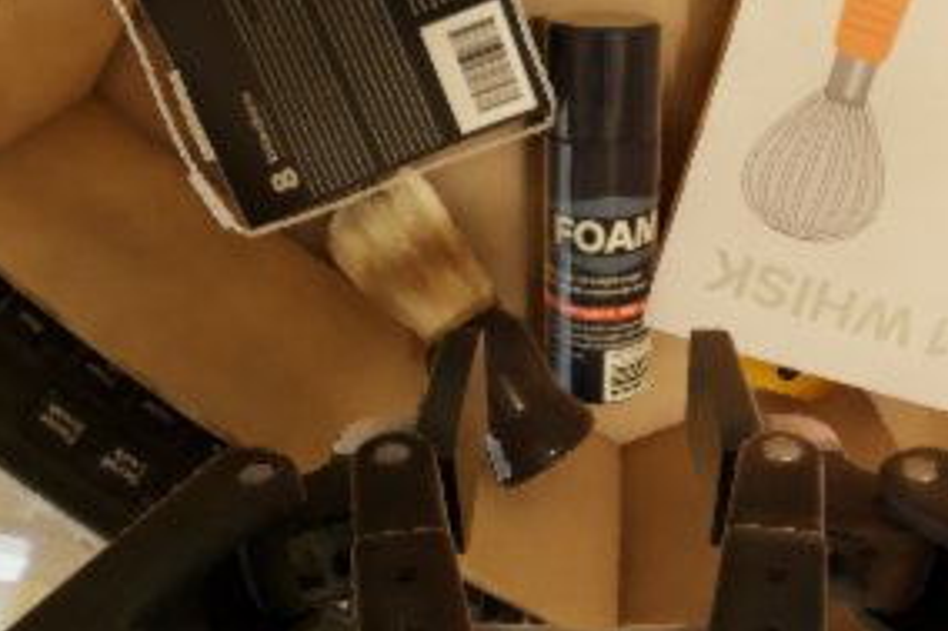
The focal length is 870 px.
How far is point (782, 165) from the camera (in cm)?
24.7
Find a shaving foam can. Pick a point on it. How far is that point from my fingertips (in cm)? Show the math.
Where the fingertips would meet: at (584, 373), depth ≈ 16.1 cm
Shaving foam can: at (605, 275), depth ≈ 25.9 cm
Forward = object depth - fingertip depth = 25.9 - 16.1 = 9.8 cm
Right of the fingertips ≈ 0.7 cm
Down from the fingertips ≈ -1.4 cm
Distance = sqrt(forward^2 + right^2 + down^2) = sqrt(9.8^2 + 0.7^2 + (-1.4)^2) = 9.9 cm
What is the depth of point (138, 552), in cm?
9.0
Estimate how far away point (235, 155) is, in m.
0.248
